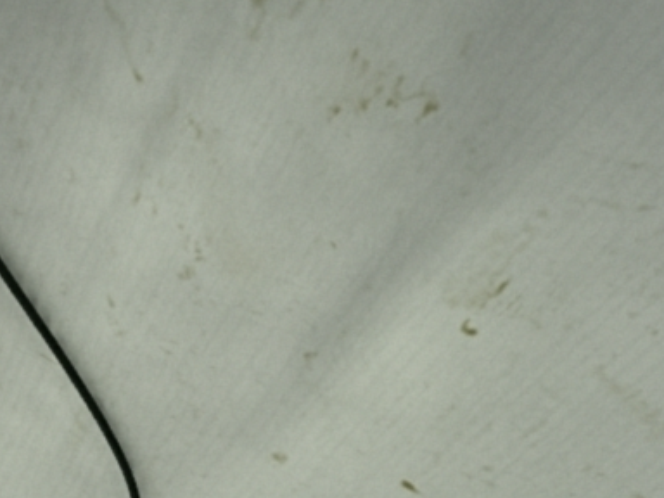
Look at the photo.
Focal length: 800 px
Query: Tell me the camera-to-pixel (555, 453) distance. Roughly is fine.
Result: Roughly 26 cm.
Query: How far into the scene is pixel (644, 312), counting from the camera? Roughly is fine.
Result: That's 23 cm.
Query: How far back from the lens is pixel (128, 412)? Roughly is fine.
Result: Approximately 26 cm.
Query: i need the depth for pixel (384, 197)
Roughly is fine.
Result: Maybe 22 cm.
